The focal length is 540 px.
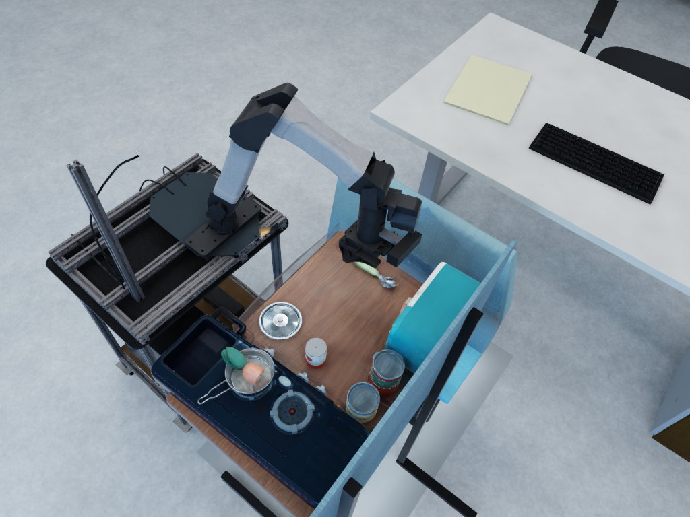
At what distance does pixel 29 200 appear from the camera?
89.79 inches

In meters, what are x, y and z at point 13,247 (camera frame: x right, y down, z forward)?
(-1.309, -0.044, 2.139)

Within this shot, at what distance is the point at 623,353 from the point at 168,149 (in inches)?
82.59

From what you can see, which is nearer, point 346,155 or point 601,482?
point 346,155

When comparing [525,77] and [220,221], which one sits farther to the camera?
[525,77]

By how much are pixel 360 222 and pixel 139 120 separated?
190.5cm

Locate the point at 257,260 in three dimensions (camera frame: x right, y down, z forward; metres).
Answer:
(-0.353, 0.007, 2.170)

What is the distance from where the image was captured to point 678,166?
1.572 m

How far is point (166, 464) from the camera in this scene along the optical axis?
170.0 cm

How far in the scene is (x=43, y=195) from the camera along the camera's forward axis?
7.545ft

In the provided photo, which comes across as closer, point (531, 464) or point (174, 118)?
point (531, 464)

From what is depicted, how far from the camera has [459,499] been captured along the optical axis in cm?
167.0

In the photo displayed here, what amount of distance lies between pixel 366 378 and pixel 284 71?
2162 mm

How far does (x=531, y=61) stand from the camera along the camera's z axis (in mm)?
1833

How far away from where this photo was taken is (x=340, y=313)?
1.260m

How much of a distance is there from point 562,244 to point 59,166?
2.221 metres

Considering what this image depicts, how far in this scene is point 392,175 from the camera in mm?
1033
